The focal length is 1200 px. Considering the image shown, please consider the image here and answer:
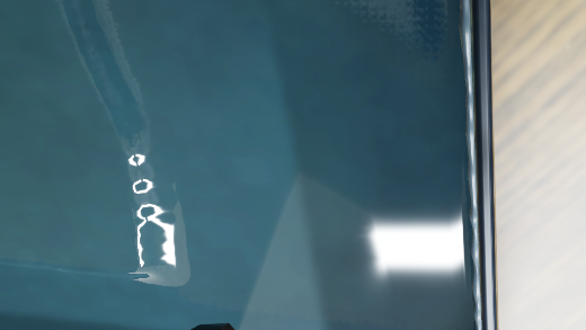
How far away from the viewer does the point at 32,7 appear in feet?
0.528

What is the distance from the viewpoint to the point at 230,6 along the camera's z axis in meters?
0.154

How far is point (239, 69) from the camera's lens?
6.36 inches

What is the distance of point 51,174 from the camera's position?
7.20 inches

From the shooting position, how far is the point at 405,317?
188mm

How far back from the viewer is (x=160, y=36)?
0.161 metres

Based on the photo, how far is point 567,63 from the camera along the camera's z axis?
0.161m

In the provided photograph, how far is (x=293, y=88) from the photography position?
0.161 meters

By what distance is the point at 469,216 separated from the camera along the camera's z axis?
16.9cm
